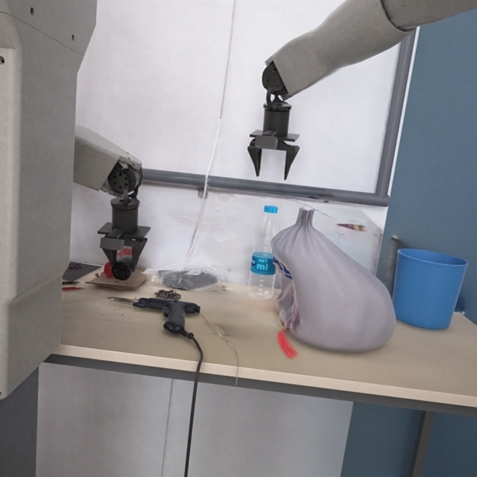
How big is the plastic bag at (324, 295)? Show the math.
Actual size ≈ 28.7 cm
Edges: (271, 239), (373, 348)
Size in pixels = √((373 - 271)² + (348 - 239)²) = 149 px
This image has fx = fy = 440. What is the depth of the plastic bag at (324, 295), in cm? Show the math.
Depth = focal length · actual size / size in pixels = 440 · 28.7 / 149 = 84.8 cm
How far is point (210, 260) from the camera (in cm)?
119.9
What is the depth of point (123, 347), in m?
0.746
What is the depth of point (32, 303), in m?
0.556
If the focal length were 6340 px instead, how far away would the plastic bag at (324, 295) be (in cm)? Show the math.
Depth = focal length · actual size / size in pixels = 6340 · 28.7 / 149 = 1221.2 cm
